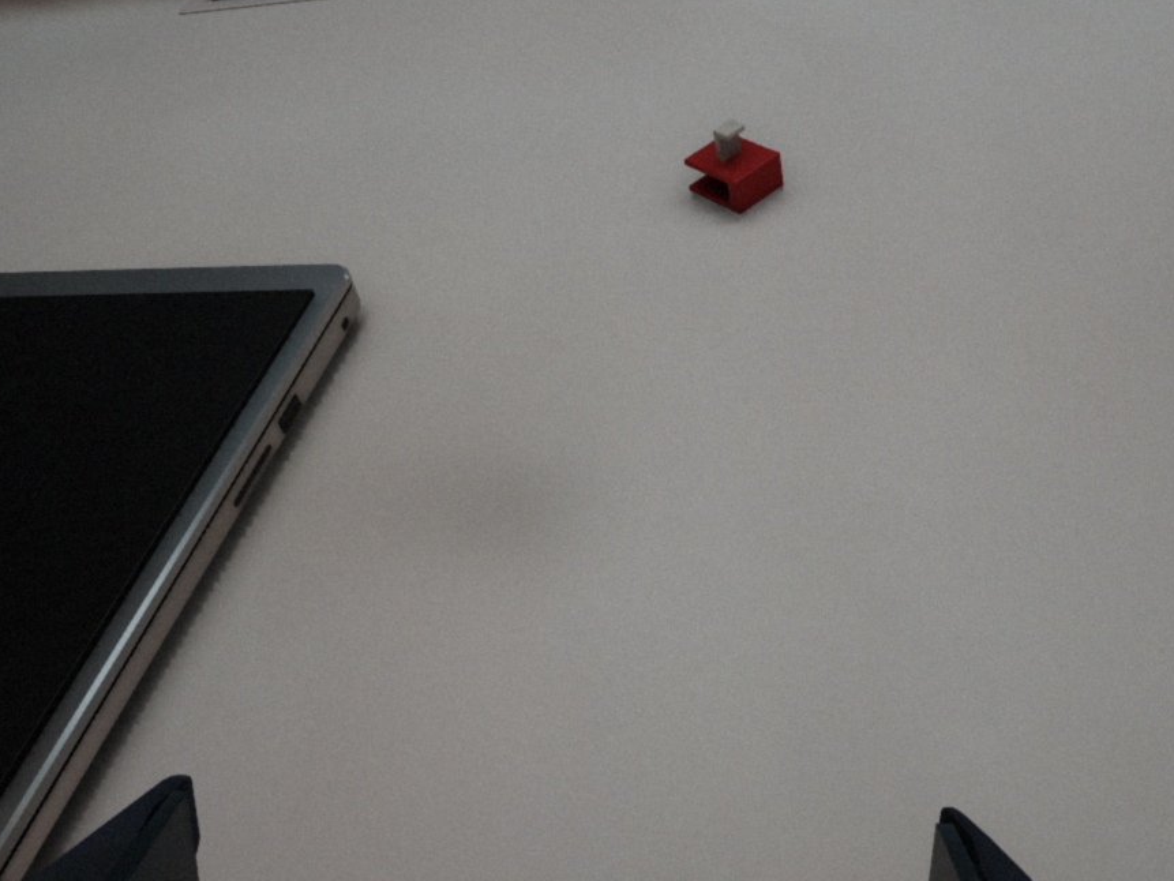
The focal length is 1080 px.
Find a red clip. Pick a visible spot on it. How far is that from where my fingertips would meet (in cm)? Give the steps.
Where the fingertips would meet: pixel (564, 859), depth ≈ 10.3 cm
Red clip: pixel (753, 177), depth ≈ 40.3 cm
Ahead = object depth - fingertip depth = 40.3 - 10.3 = 30.0 cm
Right of the fingertips ≈ 5.7 cm
Down from the fingertips ≈ -11.4 cm
Total distance = √(ahead² + right² + down²) = √(30.0² + 5.7² + (-11.4)²) = 32.6 cm
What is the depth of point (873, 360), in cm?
33.7
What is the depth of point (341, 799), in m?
0.264
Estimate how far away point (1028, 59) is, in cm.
44.8
